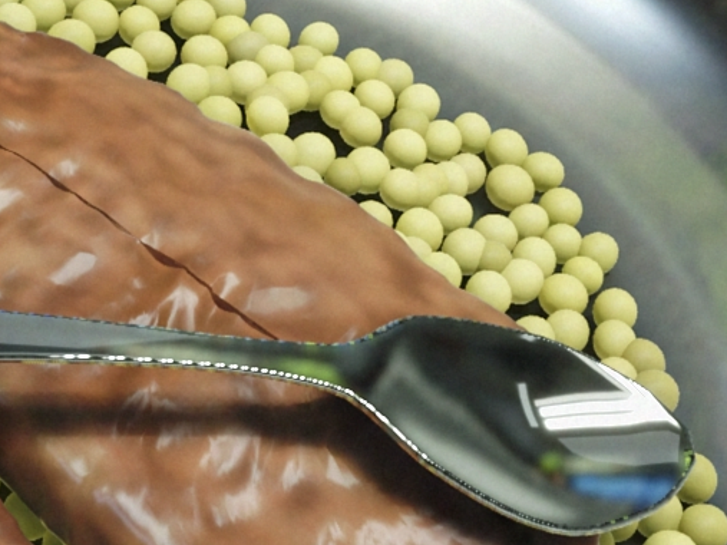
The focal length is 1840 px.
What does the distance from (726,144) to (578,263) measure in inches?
1.39

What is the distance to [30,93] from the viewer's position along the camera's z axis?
9.78 inches

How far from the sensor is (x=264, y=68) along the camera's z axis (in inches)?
11.36

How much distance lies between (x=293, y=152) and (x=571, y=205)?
44 millimetres

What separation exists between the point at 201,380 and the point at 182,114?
0.05 meters

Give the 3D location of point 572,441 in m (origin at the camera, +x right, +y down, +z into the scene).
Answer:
(0.026, 0.021, 0.233)

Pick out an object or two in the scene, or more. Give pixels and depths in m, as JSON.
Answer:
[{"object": "silver spoon", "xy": [548, 462], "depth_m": 0.230}]

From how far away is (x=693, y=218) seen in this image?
0.947 ft

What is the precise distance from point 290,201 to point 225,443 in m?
0.04

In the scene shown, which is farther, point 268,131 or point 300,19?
point 300,19

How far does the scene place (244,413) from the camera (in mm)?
224

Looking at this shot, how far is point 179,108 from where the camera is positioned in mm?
255

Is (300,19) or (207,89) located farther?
(300,19)

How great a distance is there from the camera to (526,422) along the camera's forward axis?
232mm

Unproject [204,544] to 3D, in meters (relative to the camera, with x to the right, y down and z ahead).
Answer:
(-0.018, 0.031, 0.213)

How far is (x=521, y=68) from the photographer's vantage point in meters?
0.30

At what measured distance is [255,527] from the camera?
21.7cm
